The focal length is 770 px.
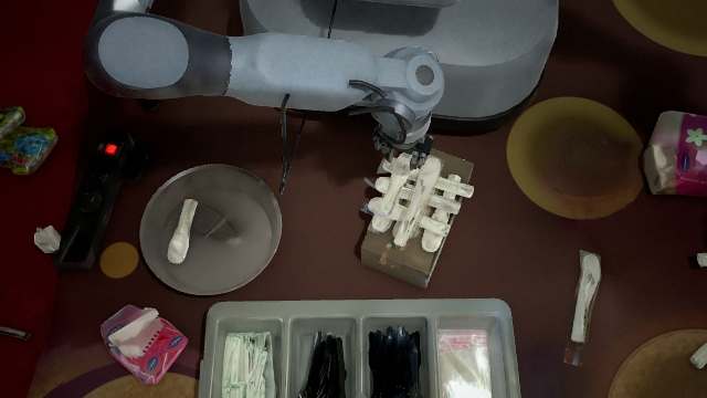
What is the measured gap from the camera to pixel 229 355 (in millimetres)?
1296

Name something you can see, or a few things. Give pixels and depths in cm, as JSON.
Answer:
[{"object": "pink tissue pack", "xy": [151, 346], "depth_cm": 129.7}, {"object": "black plastic utensil", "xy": [327, 362], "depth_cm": 127.6}, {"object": "black power strip", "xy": [97, 175], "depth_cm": 142.1}, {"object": "white cutlery packet", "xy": [176, 248], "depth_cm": 139.3}, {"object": "basin", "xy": [233, 198], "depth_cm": 145.6}, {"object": "wrapped cutlery pack", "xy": [429, 170], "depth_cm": 133.5}]

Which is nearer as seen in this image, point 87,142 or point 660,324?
point 660,324

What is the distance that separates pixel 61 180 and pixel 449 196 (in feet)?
2.431

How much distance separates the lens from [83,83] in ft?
5.150

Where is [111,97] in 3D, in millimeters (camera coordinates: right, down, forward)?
(-494, -206, 1558)

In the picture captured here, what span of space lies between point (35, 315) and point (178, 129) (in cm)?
43.9

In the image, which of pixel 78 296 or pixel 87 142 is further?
pixel 87 142

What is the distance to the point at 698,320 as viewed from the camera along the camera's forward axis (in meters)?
1.360

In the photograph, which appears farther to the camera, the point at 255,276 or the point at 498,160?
the point at 498,160

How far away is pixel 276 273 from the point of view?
1398mm

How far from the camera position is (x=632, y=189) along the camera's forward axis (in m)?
1.469

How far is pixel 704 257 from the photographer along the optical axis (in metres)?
1.349

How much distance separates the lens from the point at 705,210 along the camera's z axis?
1.450 m

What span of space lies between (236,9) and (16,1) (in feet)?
1.569

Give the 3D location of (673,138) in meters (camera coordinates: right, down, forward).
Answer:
(0.603, -0.114, 1.443)

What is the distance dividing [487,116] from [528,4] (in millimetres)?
214

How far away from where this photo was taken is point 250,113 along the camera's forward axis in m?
1.542
